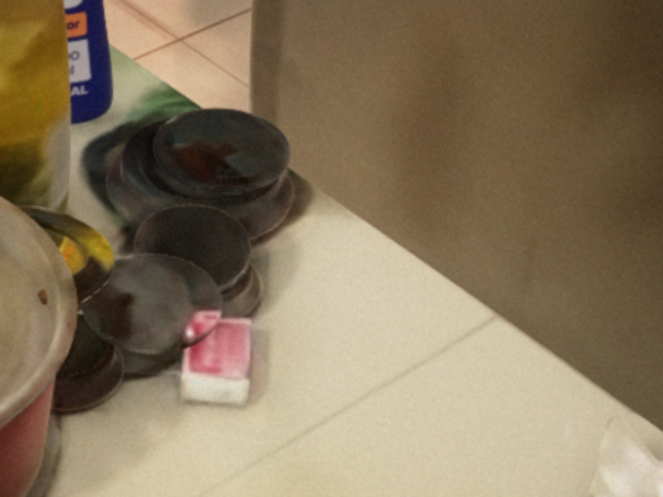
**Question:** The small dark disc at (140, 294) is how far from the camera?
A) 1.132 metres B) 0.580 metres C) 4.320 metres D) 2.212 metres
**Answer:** A

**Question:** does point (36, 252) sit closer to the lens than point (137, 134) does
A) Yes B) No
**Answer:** A

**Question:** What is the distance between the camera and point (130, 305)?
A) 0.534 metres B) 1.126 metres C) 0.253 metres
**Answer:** B

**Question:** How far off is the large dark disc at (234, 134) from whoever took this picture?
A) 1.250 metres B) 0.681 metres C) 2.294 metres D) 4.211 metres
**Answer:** A

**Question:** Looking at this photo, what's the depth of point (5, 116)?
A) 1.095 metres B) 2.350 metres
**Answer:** A

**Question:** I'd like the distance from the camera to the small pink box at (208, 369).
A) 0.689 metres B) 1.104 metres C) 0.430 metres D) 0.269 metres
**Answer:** B

